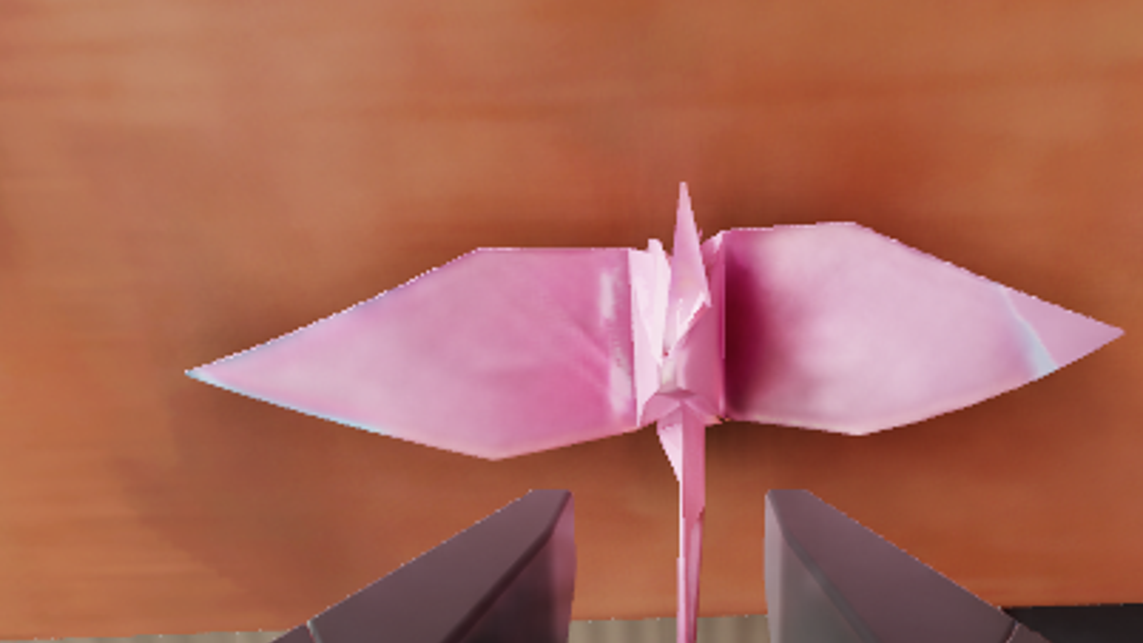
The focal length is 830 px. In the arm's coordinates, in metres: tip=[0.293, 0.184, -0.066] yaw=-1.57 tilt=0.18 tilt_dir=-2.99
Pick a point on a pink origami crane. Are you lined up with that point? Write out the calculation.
Pink origami crane: pixel (695, 365)
Spot straight below the gripper: (666, 394)
Error right in the image ≈ 0.004 m
Error up in the image ≈ 0.003 m
Image right, in the arm's axes = (cos(yaw), sin(yaw)) = (cos(-1.57), sin(-1.57)) = (0.001, -1.000)
Image up, in the arm's axes = (-sin(yaw), cos(yaw)) = (1.000, 0.001)
Move = error right * image right + error up * image up = 0.004 * (0.001, -1.000) + 0.003 * (1.000, 0.001) = (0.003, -0.004) m
New position = tip + move = (0.293, 0.184) + (0.003, -0.004) = (0.296, 0.180) m
Length of the move = sqrt(0.003^2 + (-0.004)^2) = 0.005 m
Lined up (within 0.02 m)? 0.005 < 0.02, so yes
